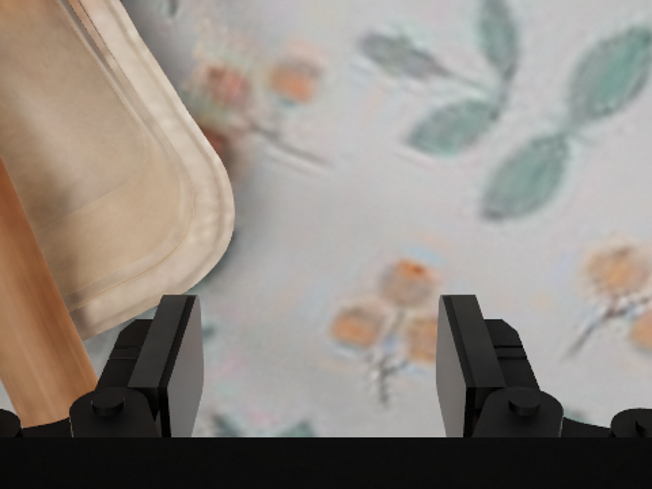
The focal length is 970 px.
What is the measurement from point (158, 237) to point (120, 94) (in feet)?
0.157

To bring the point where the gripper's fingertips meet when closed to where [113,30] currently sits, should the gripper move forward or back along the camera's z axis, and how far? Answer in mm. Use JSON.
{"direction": "forward", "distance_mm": 73}

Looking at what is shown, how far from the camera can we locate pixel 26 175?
32.2 cm

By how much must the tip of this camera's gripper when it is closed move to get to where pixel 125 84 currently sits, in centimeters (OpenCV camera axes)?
(-5.5, -6.5, 8.2)

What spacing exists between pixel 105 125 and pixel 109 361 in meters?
0.156

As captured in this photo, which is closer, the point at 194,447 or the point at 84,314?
the point at 194,447

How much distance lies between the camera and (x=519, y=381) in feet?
0.549

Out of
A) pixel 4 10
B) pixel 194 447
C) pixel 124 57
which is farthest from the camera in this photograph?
pixel 4 10

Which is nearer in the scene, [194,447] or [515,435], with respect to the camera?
[194,447]

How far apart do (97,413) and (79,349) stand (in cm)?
14.3

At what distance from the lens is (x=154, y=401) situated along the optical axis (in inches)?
6.28

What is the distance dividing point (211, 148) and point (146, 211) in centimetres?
3.9

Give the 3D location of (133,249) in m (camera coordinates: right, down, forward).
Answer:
(-0.059, 0.001, 0.300)

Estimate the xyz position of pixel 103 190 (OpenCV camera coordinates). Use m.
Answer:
(-0.073, -0.018, 0.322)

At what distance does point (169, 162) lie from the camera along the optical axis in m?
0.293

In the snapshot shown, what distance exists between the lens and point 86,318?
301 millimetres

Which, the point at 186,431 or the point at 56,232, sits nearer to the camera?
the point at 186,431

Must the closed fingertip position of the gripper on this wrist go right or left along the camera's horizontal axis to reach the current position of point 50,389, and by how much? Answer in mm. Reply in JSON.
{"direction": "left", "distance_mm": 78}

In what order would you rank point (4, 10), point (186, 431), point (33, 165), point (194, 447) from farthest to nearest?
point (33, 165) → point (4, 10) → point (186, 431) → point (194, 447)

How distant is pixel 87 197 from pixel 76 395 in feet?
0.238

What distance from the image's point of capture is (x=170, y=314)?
18.2 cm

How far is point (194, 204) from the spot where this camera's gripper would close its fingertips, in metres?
0.106

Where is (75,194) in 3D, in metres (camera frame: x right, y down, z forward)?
(-0.083, -0.016, 0.324)

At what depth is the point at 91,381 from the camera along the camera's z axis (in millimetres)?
288

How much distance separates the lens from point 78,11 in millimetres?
266

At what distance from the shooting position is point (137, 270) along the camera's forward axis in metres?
0.297

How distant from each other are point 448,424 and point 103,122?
0.589ft
